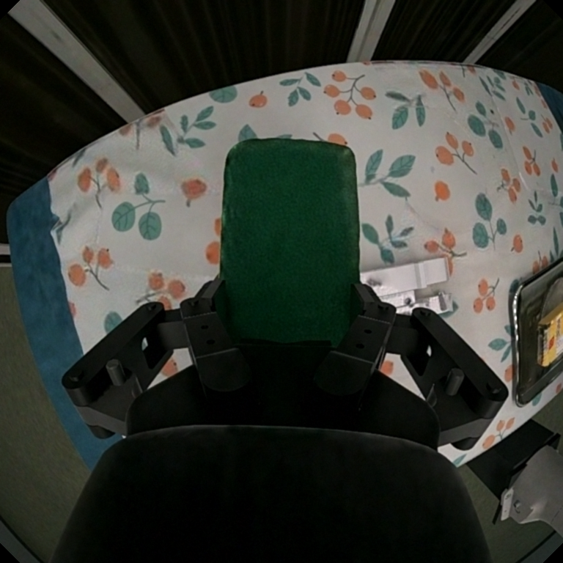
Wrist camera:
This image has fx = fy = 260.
The surface at (203,0) or the surface at (149,75), which one's closer? Answer: surface at (203,0)
Relative to the camera, is the surface at (291,75) farther off than the surface at (289,40)? Answer: No
Work out how far the surface at (53,190) is from the camera's viewpoint. (Unit: inches) Number only. Answer: 10.4
